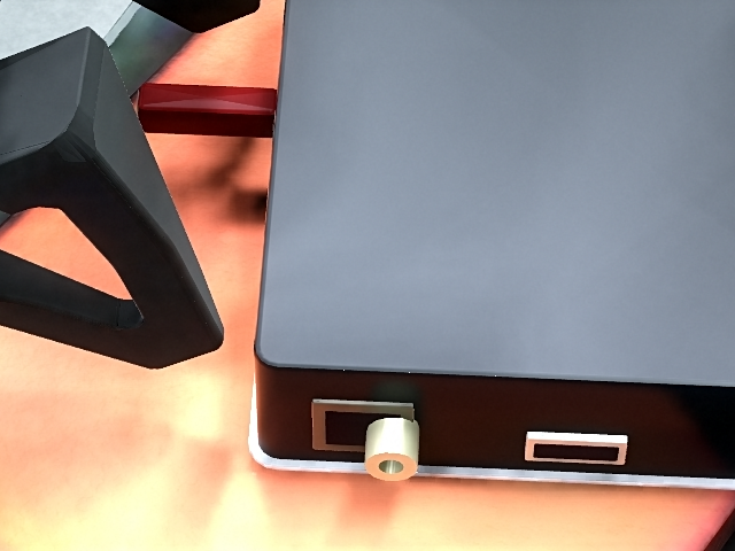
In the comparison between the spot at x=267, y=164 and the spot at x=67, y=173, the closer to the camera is the spot at x=67, y=173.
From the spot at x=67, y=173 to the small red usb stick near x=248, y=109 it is 9.5 cm.
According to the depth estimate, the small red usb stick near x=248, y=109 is 46.6 cm from the camera.
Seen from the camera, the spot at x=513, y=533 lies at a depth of 43.9 cm.
